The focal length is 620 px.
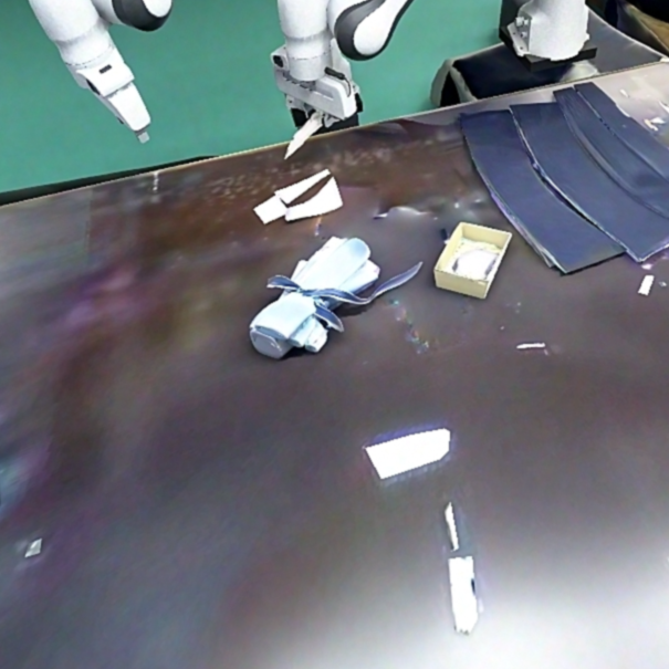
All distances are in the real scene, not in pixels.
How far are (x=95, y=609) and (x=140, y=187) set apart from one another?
932 mm

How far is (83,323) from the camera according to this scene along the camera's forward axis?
46.30 inches

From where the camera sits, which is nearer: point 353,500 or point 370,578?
point 370,578

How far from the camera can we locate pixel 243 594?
829 mm

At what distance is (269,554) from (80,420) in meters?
0.41

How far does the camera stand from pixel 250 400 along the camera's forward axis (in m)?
1.02

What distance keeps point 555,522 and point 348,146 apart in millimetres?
946

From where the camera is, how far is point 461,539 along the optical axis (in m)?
0.84

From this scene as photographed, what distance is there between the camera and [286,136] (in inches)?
115.59

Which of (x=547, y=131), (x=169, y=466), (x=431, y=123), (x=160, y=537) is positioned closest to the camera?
(x=160, y=537)

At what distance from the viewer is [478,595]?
2.609 ft

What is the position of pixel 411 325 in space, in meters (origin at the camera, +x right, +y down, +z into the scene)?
(0.135, -0.015, 1.082)

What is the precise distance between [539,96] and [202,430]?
110.6 cm

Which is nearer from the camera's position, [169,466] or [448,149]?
[169,466]

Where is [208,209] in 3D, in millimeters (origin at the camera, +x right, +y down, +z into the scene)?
(-275, -272, 1348)

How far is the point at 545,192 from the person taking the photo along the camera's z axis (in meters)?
1.23

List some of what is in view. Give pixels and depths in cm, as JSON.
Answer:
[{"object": "white paper scrap", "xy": [331, 192], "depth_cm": 133.0}]

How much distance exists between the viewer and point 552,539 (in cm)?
82.9
